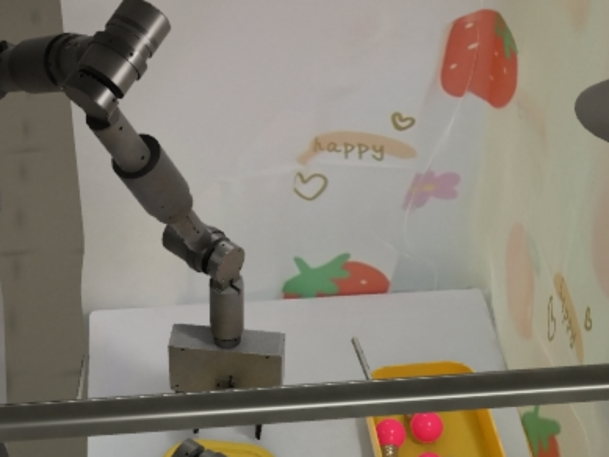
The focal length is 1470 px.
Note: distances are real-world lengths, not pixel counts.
the spot at pixel column 127, row 49 distance from the spot at pixel column 110, row 99 ... 6 cm.
the spot at pixel column 146, row 188 camera distance ... 165 cm.
the spot at pixel column 498, row 443 ↔ the spot at pixel column 116, row 166 distance ... 66 cm.
the spot at pixel column 406, row 439 ↔ the spot at pixel column 146, row 188 distance ... 59 cm.
closest between the spot at pixel column 116, row 166 and the spot at pixel column 406, row 439 ... The spot at pixel column 116, row 166.
the spot at pixel column 110, row 99 or the spot at pixel column 498, row 443 in front ... The spot at pixel column 110, row 99.
the spot at pixel column 107, row 64 observed depth ... 152 cm.
